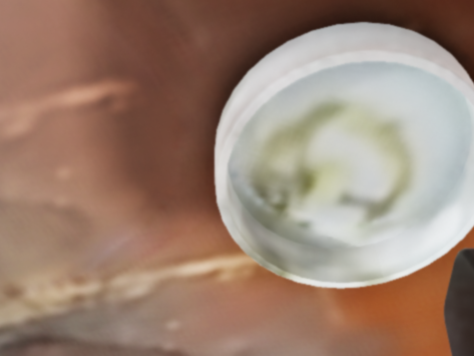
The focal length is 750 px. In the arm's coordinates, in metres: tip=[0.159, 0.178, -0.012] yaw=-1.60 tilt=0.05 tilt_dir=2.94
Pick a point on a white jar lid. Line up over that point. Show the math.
White jar lid: pixel (414, 135)
Spot straight below the gripper: (200, 149)
Offset right in the image ≈ 0.032 m
Offset up in the image ≈ 0.004 m
Image right, in the arm's axes = (cos(yaw), sin(yaw)) = (cos(-1.60), sin(-1.60)) = (-0.029, -1.000)
Image up, in the arm's axes = (-sin(yaw), cos(yaw)) = (1.000, -0.029)
Move = offset right × image right + offset up × image up = 0.032 × (-0.029, -1.000) + 0.004 × (1.000, -0.029) = (0.003, -0.032) m
Goal = tip + move = (0.159, 0.178) + (0.003, -0.032) = (0.162, 0.146) m
Length of the move = √(0.003² + (-0.032)²) = 0.032 m
Lined up already (within 0.02 m)? 0.032 ≥ 0.02, so no
